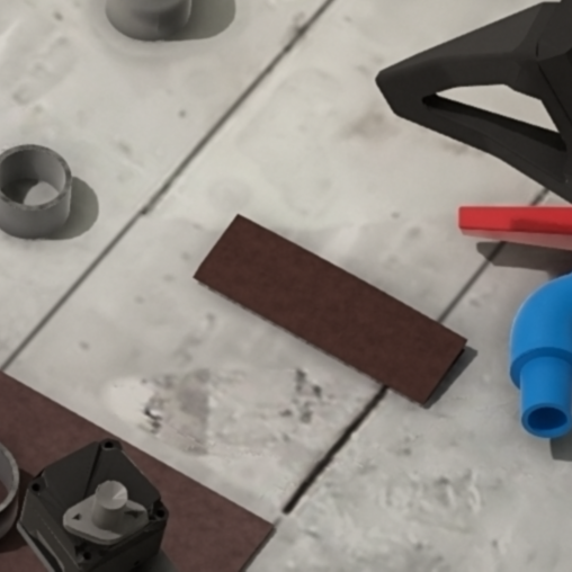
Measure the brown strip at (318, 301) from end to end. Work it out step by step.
Physical size ≈ 7.7 cm
Edges: (215, 244), (448, 373)
Size in pixels = √((448 - 215)² + (373 - 244)²) = 266 px
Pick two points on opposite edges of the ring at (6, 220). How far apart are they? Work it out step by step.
Physical size ≈ 2.7 cm
Edges: (26, 238), (33, 144)
Size in pixels = √((33 - 26)² + (238 - 144)²) = 94 px
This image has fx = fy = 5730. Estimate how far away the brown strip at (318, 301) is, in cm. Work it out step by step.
Depth = focal length × physical size / size in pixels = 5730 × 7.7 / 266 = 165.9 cm
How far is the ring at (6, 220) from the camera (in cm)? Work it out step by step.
Depth = focal length × physical size / size in pixels = 5730 × 2.7 / 94 = 164.6 cm
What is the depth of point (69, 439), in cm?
158.5
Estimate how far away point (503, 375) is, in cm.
160.5
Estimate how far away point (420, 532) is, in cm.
157.2
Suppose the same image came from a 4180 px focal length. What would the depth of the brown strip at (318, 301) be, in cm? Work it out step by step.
Depth = focal length × physical size / size in pixels = 4180 × 7.7 / 266 = 121.0 cm
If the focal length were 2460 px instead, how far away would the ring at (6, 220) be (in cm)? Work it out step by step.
Depth = focal length × physical size / size in pixels = 2460 × 2.7 / 94 = 70.7 cm
